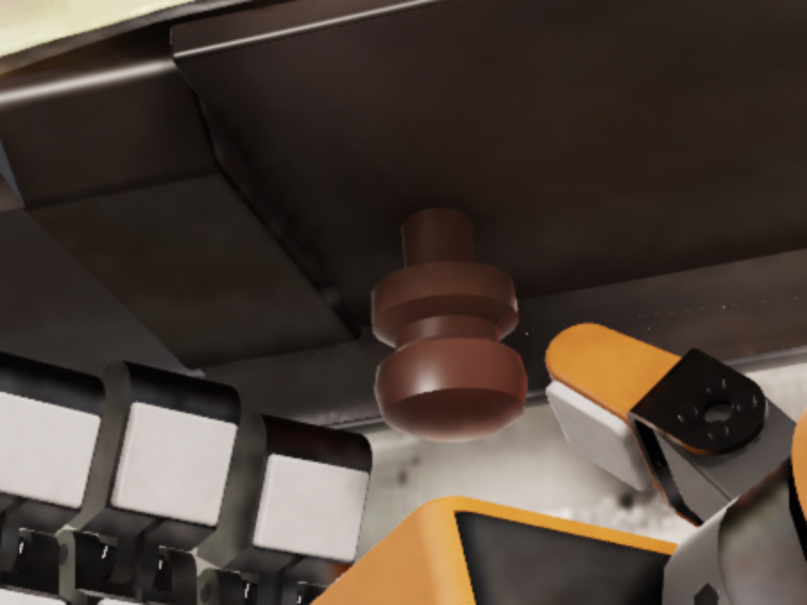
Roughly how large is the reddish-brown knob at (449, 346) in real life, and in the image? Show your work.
Physical size ≈ 5.2 cm
Opposite edges: (445, 207), (452, 442)
Apparent size = √((452 - 445)² + (442 - 207)²) = 235 px
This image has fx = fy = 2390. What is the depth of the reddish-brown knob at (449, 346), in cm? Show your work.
Distance from the camera = focal length · physical size / apparent size = 2390 · 5.2 / 235 = 52.9 cm
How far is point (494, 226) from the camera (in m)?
0.541
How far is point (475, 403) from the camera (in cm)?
51.3
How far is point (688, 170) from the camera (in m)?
0.522
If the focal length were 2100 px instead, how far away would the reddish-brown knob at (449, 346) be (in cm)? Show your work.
Distance from the camera = focal length · physical size / apparent size = 2100 · 5.2 / 235 = 46.5 cm
